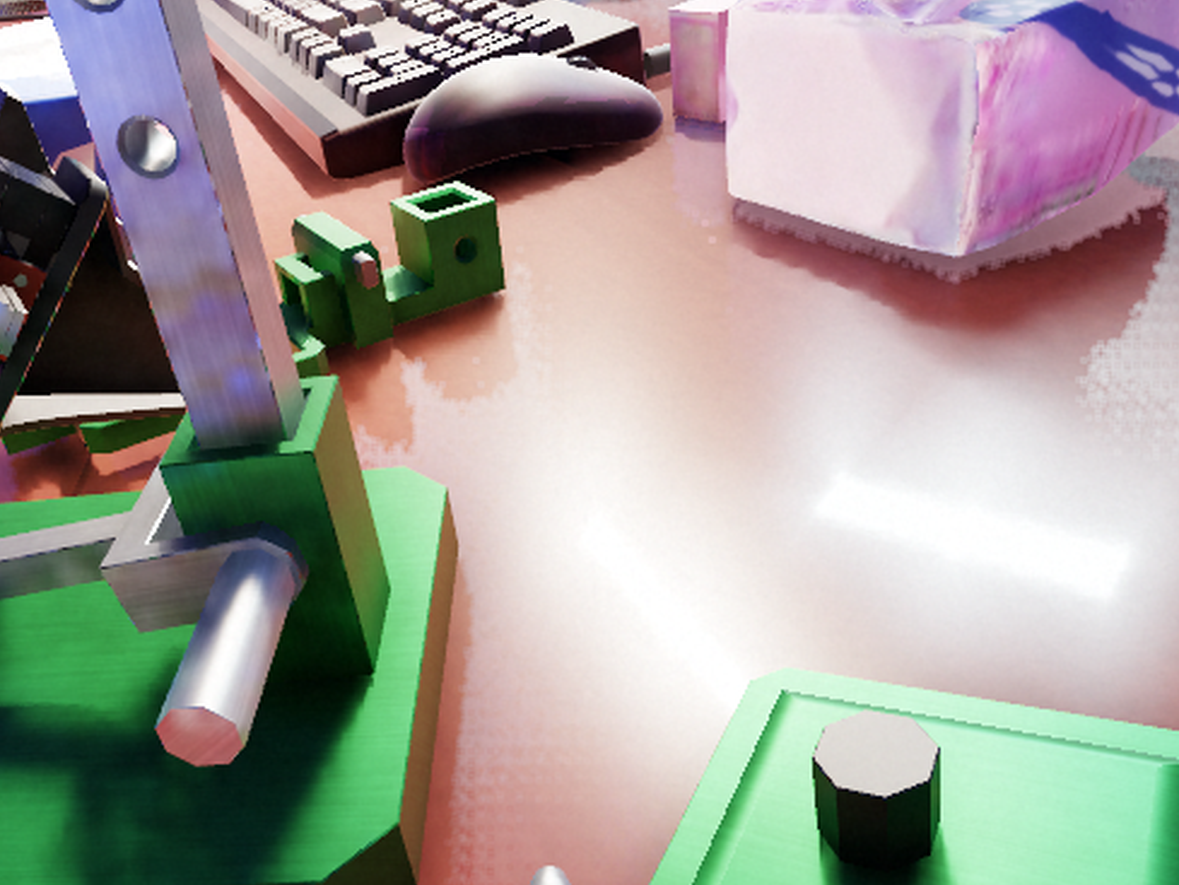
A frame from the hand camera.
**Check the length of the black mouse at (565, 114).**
0.097 metres

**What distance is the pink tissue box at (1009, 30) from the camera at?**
0.300 metres

